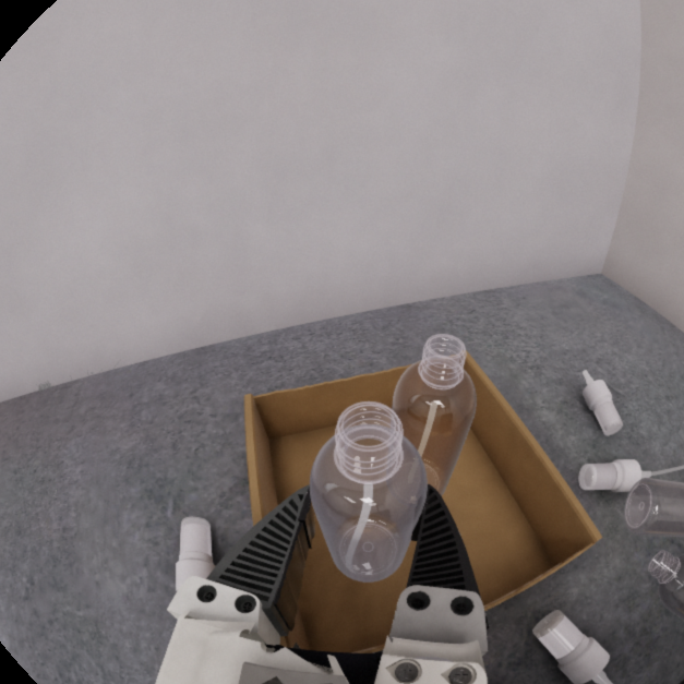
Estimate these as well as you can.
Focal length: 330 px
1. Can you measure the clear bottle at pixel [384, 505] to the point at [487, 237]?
Going straight from the clear bottle at pixel [384, 505] to the point at [487, 237] covers 13.6 inches.
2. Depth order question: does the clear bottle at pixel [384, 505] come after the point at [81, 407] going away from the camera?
No.
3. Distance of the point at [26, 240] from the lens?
The camera sees the point at [26, 240] at a depth of 7.5 inches.
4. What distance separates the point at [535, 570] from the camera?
From the lens, the point at [535, 570] is about 5.0 inches away.
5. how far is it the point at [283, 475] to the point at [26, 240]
Between the point at [283, 475] and the point at [26, 240], the distance is 12.2 inches.
